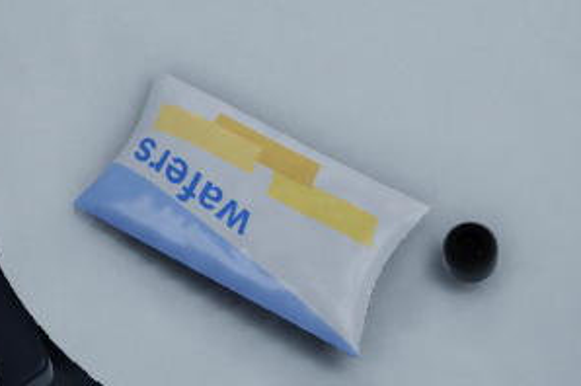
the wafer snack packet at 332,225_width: 60 mm
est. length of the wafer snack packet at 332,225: 104 mm
